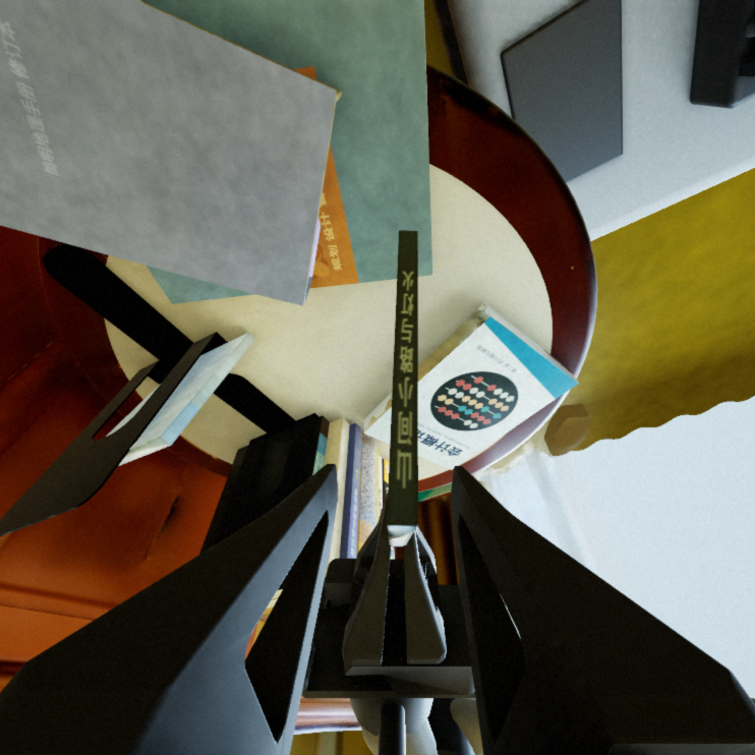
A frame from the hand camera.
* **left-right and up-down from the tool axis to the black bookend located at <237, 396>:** left 21.0 centimetres and down 12.3 centimetres
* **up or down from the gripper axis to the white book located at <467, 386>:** down
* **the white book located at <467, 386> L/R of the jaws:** right
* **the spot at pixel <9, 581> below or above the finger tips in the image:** below
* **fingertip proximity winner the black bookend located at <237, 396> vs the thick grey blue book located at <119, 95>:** the thick grey blue book
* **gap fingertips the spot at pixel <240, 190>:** 19.7 centimetres
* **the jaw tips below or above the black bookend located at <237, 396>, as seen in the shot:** below
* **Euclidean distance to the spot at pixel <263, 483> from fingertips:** 36.4 centimetres
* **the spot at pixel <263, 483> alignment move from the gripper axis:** left 17.7 centimetres and down 22.0 centimetres
